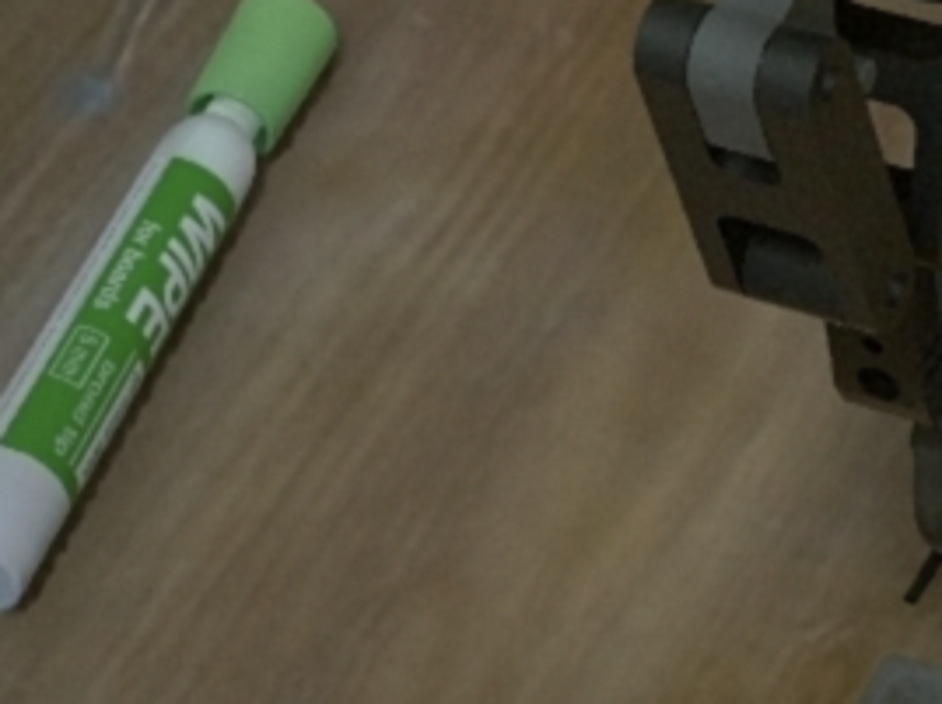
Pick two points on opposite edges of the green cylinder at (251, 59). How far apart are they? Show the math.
Real span ~ 1.6 cm
Opposite edges: (219, 42), (308, 91)
Span in the image = sqrt((308 - 219)**2 + (91 - 42)**2) = 102 px
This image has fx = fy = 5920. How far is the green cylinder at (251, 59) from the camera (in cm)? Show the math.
Depth = focal length * real span / span in the image = 5920 * 1.6 / 102 = 92.9 cm
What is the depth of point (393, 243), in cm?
94.1
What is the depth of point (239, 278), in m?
0.939
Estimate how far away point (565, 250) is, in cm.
93.7
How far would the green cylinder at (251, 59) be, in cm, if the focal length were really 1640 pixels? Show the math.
Depth = focal length * real span / span in the image = 1640 * 1.6 / 102 = 25.7 cm
